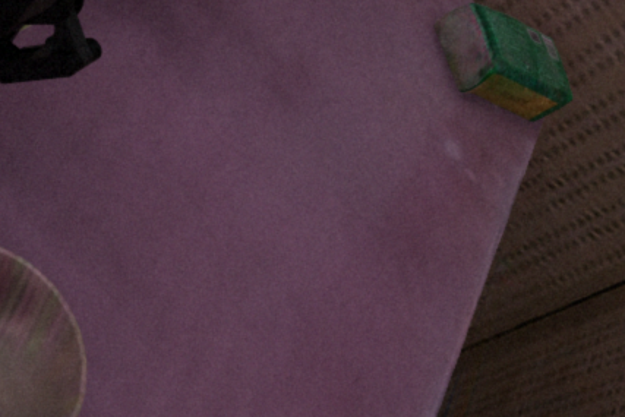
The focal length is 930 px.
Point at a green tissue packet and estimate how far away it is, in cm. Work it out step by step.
Location: (511, 79)
Endpoints: (434, 32), (570, 90)
Size in pixels = √((570 - 434)² + (90 - 32)²) = 148 px
True size ≈ 16.6 cm
Depth = focal length × true size / size in pixels = 930 × 16.6 / 148 = 104.3 cm
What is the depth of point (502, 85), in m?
0.973
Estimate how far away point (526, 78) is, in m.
0.972
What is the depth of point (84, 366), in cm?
47.8
